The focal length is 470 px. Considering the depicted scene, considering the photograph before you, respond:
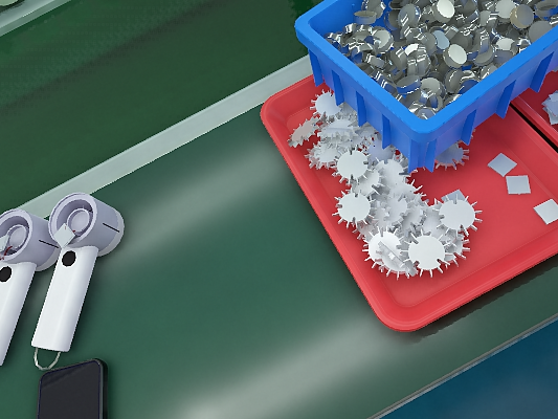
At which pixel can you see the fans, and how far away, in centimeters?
(85,238), 52.6 centimeters

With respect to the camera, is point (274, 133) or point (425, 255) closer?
point (425, 255)

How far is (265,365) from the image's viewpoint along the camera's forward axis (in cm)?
46.9

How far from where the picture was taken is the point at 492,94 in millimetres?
423

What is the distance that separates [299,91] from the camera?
59.3cm

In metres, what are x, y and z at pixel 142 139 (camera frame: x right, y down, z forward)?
(-0.191, -0.098, 0.666)

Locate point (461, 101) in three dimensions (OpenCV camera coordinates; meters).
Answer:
(0.162, -0.096, 0.412)

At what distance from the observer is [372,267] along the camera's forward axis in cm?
46.6

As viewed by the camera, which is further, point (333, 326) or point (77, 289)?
point (77, 289)

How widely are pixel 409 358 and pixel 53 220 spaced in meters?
0.417

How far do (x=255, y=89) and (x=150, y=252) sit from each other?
0.849ft

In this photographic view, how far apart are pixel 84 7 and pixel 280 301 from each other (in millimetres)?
671

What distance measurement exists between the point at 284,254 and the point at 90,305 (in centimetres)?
23.4

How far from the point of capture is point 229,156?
599 millimetres

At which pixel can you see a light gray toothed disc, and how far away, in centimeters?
[296,136], 55.5 centimeters

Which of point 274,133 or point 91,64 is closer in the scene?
point 274,133

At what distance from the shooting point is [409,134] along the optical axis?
1.380 feet

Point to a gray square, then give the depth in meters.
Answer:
[507, 164], 0.498 meters

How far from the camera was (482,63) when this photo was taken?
48.1 cm

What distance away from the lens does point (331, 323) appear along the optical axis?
0.472 metres
